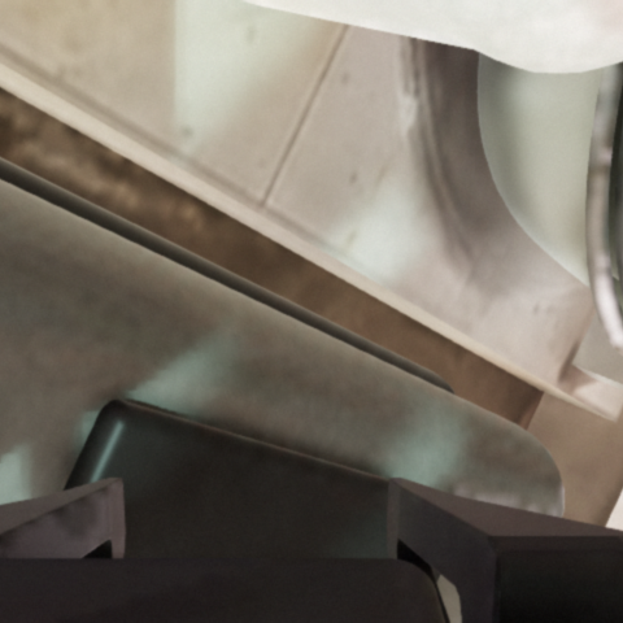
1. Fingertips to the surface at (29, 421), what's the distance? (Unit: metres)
0.068 metres.
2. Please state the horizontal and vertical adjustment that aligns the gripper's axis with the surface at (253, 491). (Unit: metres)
Left 0.002 metres, down 0.041 metres.
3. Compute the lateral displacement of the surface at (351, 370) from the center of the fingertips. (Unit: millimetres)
Right 31 millimetres.
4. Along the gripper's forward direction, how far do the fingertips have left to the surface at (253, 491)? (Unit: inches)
3.4 inches.
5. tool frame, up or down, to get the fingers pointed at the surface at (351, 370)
Down.
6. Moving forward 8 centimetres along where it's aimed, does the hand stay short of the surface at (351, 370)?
Yes.
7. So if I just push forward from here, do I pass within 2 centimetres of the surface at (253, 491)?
No.
